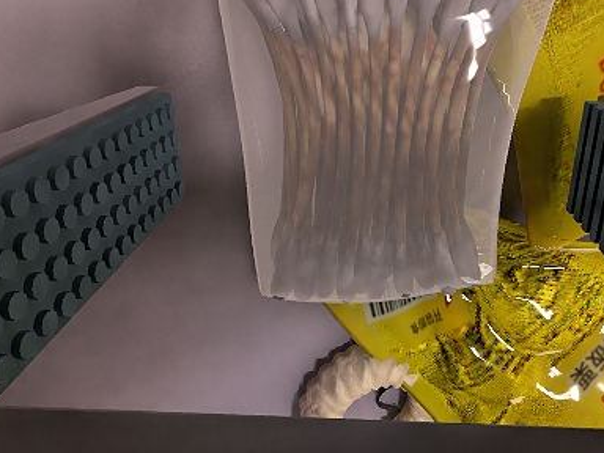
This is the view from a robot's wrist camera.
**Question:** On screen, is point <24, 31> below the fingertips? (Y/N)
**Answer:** N.

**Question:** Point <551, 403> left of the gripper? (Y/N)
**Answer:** N.

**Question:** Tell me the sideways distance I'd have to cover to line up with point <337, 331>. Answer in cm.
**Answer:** 1.1 centimeters to the left to line up with point <337, 331>.

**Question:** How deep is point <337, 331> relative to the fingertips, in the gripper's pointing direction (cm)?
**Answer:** 2.2 centimeters or so.

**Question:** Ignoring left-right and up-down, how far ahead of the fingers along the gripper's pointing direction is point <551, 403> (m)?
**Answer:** 0.007 meters or so.

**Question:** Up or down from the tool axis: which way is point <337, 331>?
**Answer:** In the end effector's frame, the vertical direction toward point <337, 331> is down.

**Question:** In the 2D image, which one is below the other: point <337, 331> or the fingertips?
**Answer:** In the 2D image, point <337, 331> is below the fingertips.

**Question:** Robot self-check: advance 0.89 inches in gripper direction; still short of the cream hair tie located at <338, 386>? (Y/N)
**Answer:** N.

